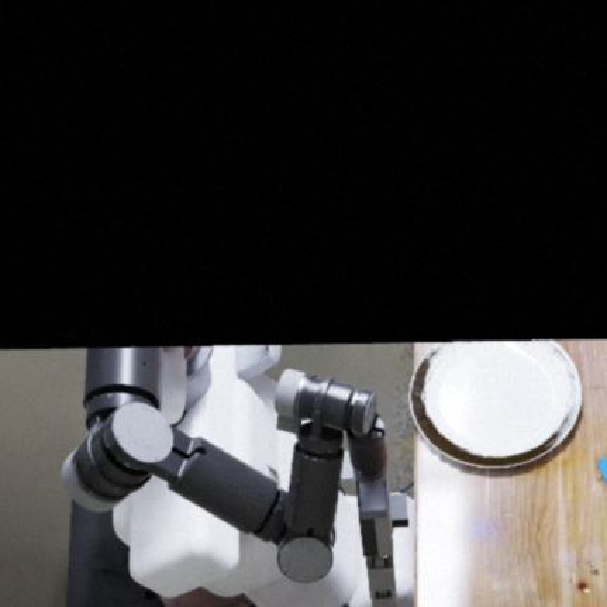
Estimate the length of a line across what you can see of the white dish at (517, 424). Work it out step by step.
Physical span ≈ 25.7 cm
Opposite edges: (410, 404), (579, 404)
Span in the image = 579 − 410 = 169 px
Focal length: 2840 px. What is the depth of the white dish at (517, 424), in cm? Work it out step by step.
Distance from the camera = focal length × physical span / span in the image = 2840 × 25.7 / 169 = 431.9 cm
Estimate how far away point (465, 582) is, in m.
4.161
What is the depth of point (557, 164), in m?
2.584
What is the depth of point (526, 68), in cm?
264.7
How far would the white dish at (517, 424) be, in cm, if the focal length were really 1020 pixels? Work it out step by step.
Distance from the camera = focal length × physical span / span in the image = 1020 × 25.7 / 169 = 155.1 cm
